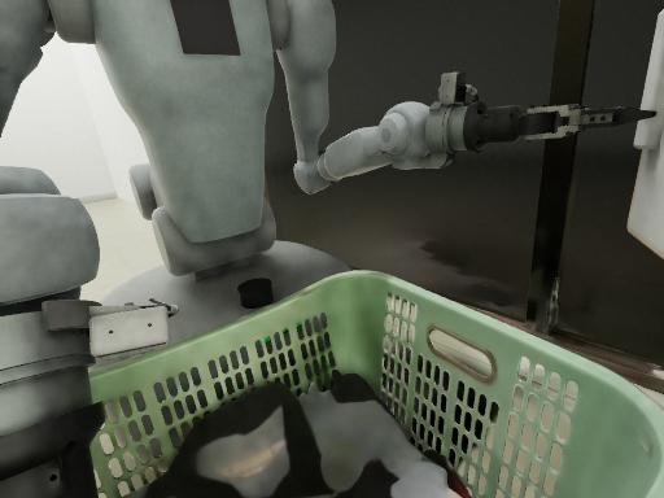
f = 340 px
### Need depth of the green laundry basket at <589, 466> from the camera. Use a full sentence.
The green laundry basket at <589, 466> sits 292 mm from the camera.

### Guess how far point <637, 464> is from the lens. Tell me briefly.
Along the camera's viewing axis, point <637, 464> is 244 mm out.

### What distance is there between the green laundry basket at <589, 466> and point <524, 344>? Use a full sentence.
The vector from the green laundry basket at <589, 466> to point <524, 344> has a length of 108 mm.

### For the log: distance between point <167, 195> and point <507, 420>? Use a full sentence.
Measured in 3D, the distance from point <167, 195> to point <507, 420> is 575 mm.

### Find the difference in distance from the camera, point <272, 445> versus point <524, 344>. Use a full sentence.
The depth offset of point <272, 445> relative to point <524, 344> is 135 mm.

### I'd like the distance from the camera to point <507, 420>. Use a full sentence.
As far as I can tell, point <507, 420> is 359 mm from the camera.

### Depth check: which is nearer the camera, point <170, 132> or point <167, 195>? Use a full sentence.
Point <170, 132> and point <167, 195> differ in depth, and the closer of them is point <170, 132>.

